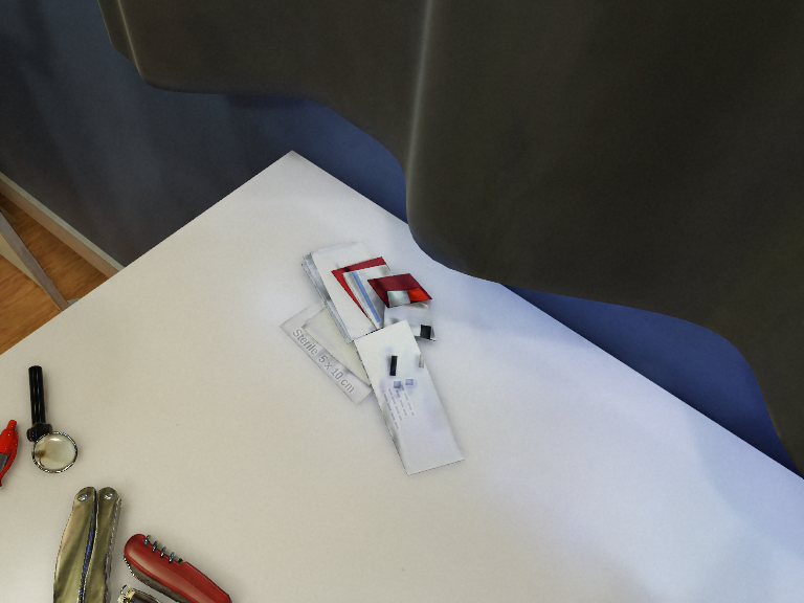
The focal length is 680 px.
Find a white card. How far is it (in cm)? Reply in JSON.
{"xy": [395, 314], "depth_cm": 62.7}
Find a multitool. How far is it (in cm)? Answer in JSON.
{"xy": [90, 530], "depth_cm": 48.6}
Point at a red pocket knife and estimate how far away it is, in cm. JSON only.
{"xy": [142, 558], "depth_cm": 48.0}
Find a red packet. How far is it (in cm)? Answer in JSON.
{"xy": [410, 288], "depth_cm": 65.2}
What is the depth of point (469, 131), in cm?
41.3
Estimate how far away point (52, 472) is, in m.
0.524
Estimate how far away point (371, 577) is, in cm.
50.2
